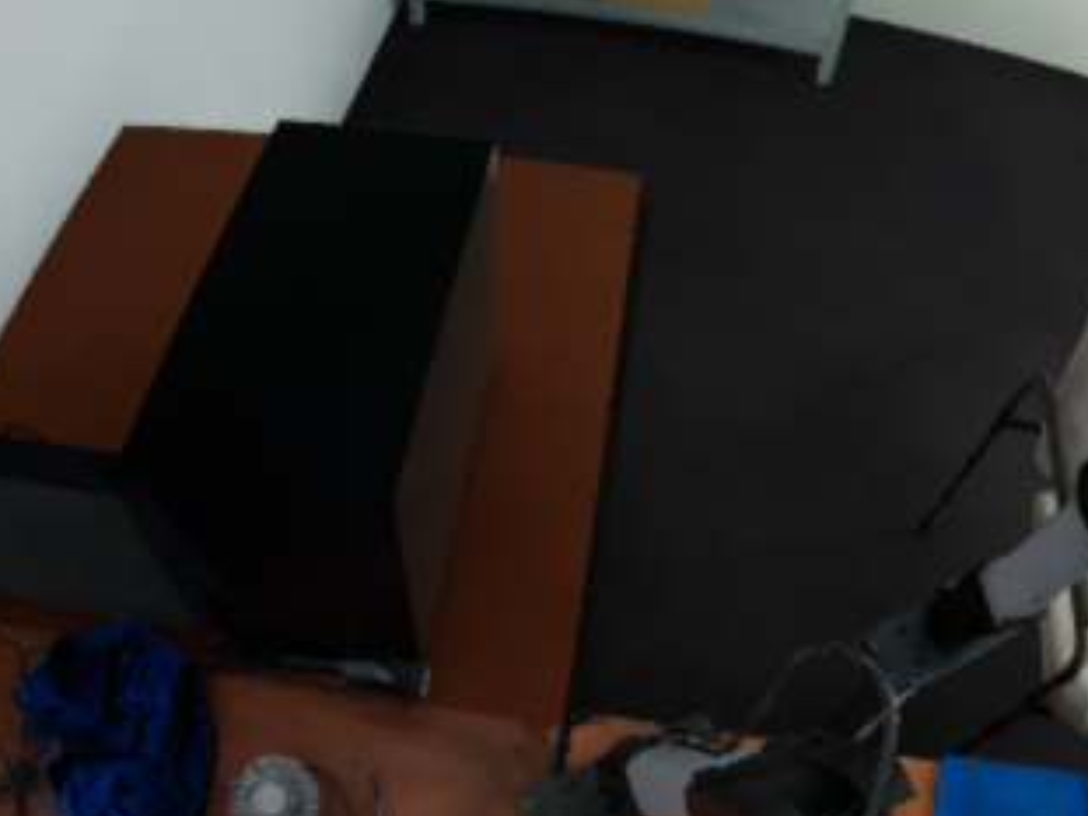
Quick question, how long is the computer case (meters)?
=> 0.536 meters
